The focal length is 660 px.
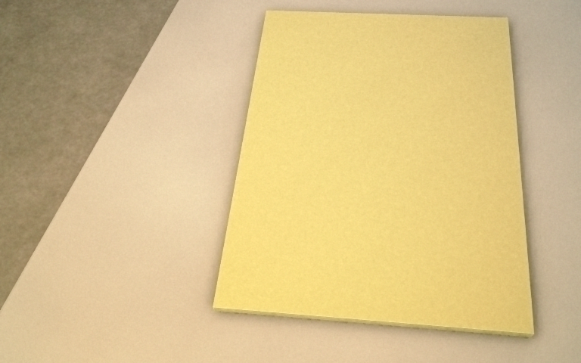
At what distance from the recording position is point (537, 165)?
0.49 metres

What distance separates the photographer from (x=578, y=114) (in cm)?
51.6

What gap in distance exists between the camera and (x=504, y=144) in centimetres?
49.8

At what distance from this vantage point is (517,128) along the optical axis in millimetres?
505

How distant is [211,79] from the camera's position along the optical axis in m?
0.56

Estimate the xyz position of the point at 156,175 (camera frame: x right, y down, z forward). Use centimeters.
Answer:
(-10.4, -0.5, 51.2)

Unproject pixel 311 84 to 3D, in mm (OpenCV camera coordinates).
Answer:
(17, -80, 541)

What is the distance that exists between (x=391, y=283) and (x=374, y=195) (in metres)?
0.07

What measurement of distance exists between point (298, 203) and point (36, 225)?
100.0cm

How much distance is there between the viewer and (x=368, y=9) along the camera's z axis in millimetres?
591

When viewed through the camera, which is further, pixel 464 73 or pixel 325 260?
pixel 464 73

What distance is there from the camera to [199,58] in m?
0.57

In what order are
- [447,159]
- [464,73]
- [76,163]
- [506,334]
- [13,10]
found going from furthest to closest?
[13,10]
[76,163]
[464,73]
[447,159]
[506,334]

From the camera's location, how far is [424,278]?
0.45 meters

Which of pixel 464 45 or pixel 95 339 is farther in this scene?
pixel 464 45

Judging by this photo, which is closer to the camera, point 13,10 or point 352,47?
point 352,47

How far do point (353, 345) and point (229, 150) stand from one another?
0.599ft

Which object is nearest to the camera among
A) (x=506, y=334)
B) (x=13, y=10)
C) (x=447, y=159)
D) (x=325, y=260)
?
(x=506, y=334)

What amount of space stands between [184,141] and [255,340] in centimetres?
17.6

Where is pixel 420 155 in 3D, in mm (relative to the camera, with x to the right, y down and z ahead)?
(98, -20, 498)

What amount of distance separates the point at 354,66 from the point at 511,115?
5.15 inches

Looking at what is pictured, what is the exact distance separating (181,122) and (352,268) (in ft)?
0.62

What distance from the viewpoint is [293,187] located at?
490 millimetres
